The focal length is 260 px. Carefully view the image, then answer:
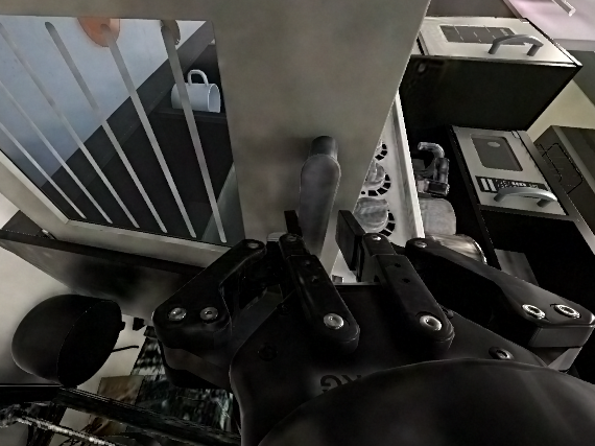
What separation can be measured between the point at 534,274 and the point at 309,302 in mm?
738

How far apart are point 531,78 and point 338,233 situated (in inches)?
29.34

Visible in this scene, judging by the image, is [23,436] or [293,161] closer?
[293,161]

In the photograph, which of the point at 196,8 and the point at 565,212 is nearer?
the point at 196,8

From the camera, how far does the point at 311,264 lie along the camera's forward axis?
0.320 feet

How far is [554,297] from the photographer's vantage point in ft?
0.319

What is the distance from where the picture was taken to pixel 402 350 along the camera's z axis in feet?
0.247

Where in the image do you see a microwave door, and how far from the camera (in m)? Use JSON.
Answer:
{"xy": [492, 155], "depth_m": 0.686}

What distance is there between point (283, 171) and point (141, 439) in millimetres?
643

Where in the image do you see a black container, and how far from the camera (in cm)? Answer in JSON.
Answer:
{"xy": [79, 351], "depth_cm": 41.2}

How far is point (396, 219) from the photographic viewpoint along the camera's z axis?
13.57 inches

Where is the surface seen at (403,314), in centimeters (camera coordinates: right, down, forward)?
(2.8, 2.6, 7.9)

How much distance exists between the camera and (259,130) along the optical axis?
0.139 metres

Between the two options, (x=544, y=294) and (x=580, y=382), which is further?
(x=544, y=294)

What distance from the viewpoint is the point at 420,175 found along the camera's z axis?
696 millimetres

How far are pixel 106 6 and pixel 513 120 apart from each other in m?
0.879

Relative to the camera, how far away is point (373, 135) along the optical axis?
135 mm

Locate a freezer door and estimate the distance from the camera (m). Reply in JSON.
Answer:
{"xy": [490, 41], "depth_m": 0.687}

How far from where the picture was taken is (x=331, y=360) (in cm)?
7.0

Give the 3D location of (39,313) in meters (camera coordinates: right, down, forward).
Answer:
(-0.381, 0.133, 0.336)
